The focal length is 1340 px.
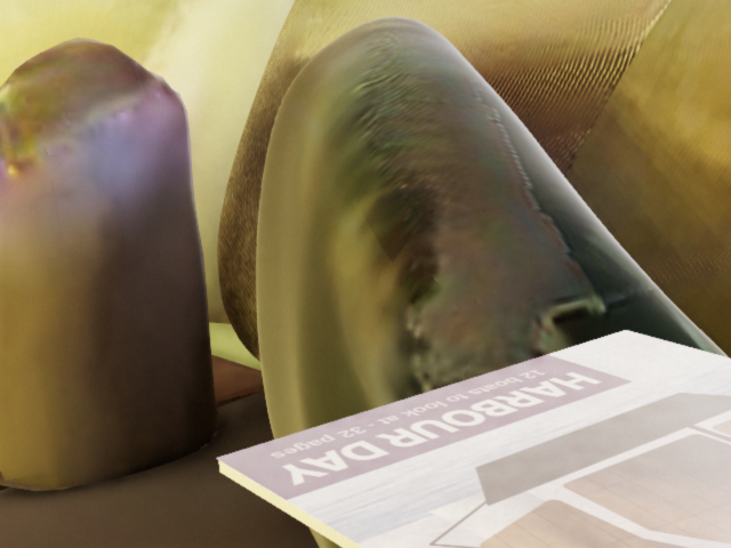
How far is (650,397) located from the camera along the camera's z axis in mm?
379

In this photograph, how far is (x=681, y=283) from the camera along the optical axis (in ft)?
2.48

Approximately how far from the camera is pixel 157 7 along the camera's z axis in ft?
4.04

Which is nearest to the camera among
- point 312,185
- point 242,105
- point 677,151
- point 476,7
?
point 312,185

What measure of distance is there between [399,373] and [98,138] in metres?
0.47

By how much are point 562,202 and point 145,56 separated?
746 millimetres

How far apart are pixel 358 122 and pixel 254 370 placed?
587mm

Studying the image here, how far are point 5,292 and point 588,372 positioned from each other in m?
0.62

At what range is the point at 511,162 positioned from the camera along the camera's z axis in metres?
0.56

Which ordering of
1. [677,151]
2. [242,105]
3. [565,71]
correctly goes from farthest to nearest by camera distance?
[242,105], [565,71], [677,151]

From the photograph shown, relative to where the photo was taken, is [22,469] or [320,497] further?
[22,469]

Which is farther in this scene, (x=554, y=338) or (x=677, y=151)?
(x=677, y=151)

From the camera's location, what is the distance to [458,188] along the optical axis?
544 millimetres

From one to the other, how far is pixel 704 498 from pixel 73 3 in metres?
1.09

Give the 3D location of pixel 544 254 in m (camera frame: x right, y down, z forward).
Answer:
(0.069, -0.008, 0.514)

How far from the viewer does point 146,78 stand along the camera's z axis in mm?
947

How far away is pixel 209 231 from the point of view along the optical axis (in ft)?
3.81

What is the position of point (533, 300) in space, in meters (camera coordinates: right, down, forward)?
(0.063, 0.010, 0.503)

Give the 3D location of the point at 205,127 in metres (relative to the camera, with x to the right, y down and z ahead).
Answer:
(-0.140, -0.128, 1.165)

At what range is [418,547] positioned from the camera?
0.986 ft

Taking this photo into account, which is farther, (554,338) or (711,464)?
(554,338)

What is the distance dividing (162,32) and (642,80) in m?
0.55

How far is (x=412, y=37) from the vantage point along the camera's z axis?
0.75 metres
